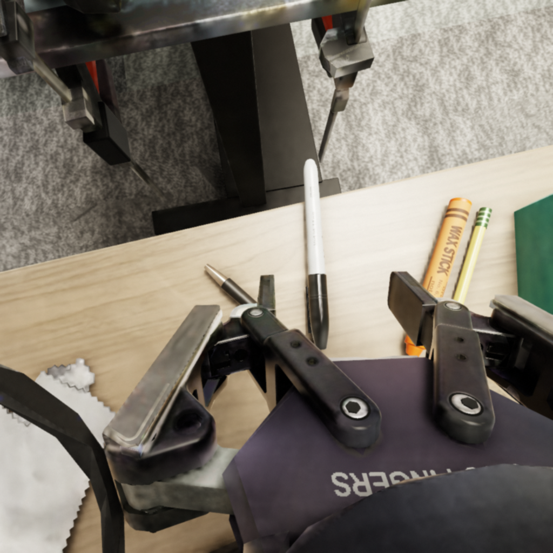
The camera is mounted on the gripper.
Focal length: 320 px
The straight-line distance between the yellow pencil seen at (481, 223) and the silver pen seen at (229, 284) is 18.4 centimeters.
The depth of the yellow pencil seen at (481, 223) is 22.5 centimeters.
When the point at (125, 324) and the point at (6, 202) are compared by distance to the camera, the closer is the point at (125, 324).
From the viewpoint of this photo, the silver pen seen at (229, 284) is 21.9 centimeters away.
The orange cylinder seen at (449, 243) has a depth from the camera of 21.7 centimeters.
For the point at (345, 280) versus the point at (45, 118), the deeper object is the point at (45, 118).
